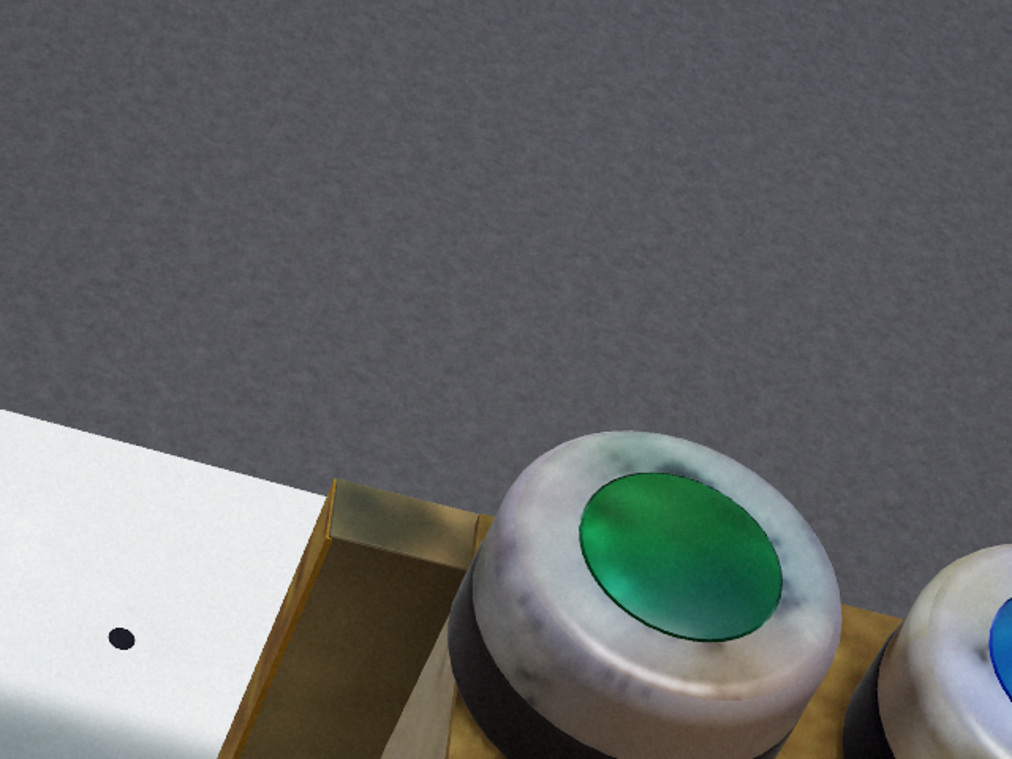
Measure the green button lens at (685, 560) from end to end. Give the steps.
Actual size ≈ 3.9 cm
Edge pixels: (586, 510), (774, 605)
Apparent size = √((774 − 586)² + (605 − 510)²) = 211 px
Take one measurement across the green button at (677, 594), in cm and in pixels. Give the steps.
Actual size ≈ 7.3 cm
Edge pixels: (455, 594), (839, 594)
Apparent size = 839 − 455 = 384 px
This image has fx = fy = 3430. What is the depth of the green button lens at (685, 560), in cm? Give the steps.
Distance from the camera = focal length × actual size ÷ apparent size = 3430 × 3.9 ÷ 211 = 63.4 cm
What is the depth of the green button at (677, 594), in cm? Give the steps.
Distance from the camera = focal length × actual size ÷ apparent size = 3430 × 7.3 ÷ 384 = 65.2 cm
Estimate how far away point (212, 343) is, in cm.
242.5
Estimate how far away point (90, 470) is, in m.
1.224
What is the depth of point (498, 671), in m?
0.639
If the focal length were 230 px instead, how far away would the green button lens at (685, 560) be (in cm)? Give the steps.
Distance from the camera = focal length × actual size ÷ apparent size = 230 × 3.9 ÷ 211 = 4.3 cm
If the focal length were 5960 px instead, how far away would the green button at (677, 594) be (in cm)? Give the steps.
Distance from the camera = focal length × actual size ÷ apparent size = 5960 × 7.3 ÷ 384 = 113.3 cm
